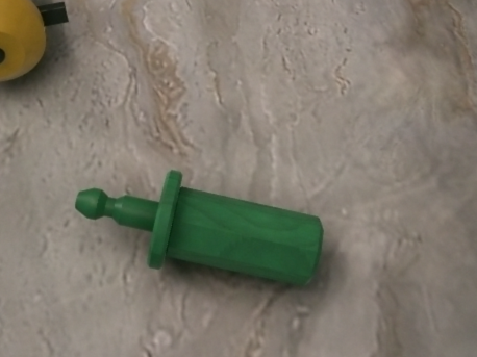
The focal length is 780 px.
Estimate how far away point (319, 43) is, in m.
0.31
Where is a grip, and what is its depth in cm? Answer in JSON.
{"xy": [241, 250], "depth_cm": 24.1}
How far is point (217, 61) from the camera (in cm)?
30.1
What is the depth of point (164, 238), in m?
0.23
